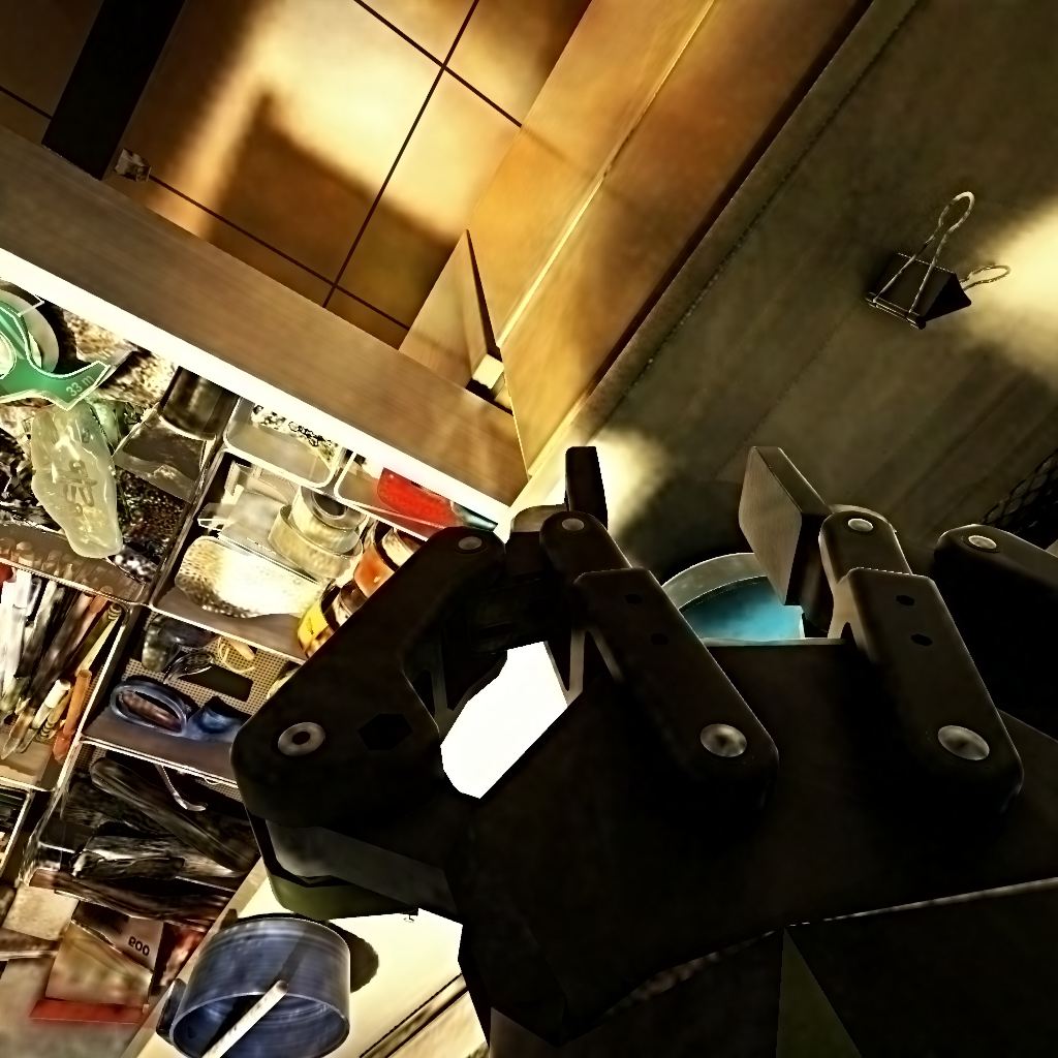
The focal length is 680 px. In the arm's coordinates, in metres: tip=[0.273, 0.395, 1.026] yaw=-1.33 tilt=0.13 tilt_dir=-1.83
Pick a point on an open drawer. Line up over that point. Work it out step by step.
Open drawer: at (148, 282)
Going straight down, the gripper lands at: (476, 154)
Offset right in the image: about -0.200 m
Offset up in the image: about 0.003 m
Image right, in the arm's axes = (cos(yaw), sin(yaw)) = (cos(-1.33), sin(-1.33)) = (0.238, -0.971)
Image up, in the arm's axes = (-sin(yaw), cos(yaw)) = (0.971, 0.238)
Move = offset right * image right + offset up * image up = -0.200 * (0.238, -0.971) + 0.003 * (0.971, 0.238) = (-0.045, 0.195) m
Goal = tip + move = (0.273, 0.395) + (-0.045, 0.195) = (0.228, 0.590) m
Distance to move = sqrt((-0.045)^2 + 0.195^2) = 0.200 m
Lined up before moving (within 0.02 m)? 0.200 >= 0.02, so no
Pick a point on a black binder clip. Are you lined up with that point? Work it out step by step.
Black binder clip: at (914, 280)
Going straight down, the gripper lands at: (476, 154)
Offset right in the image: about 0.116 m
Offset up in the image: about 0.023 m, after correcting for the viewing angle (in raw pixels, the point is below the landing spot)
Image right, in the arm's axes = (cos(yaw), sin(yaw)) = (cos(-1.33), sin(-1.33)) = (0.238, -0.971)
Image up, in the arm's axes = (-sin(yaw), cos(yaw)) = (0.971, 0.238)
Move = offset right * image right + offset up * image up = 0.116 * (0.238, -0.971) + 0.023 * (0.971, 0.238) = (0.050, -0.107) m
Goal = tip + move = (0.273, 0.395) + (0.050, -0.107) = (0.323, 0.288) m
Distance to move = sqrt(0.050^2 + (-0.107)^2) = 0.118 m
Lined up (within 0.02 m)? 0.118 >= 0.02, so no
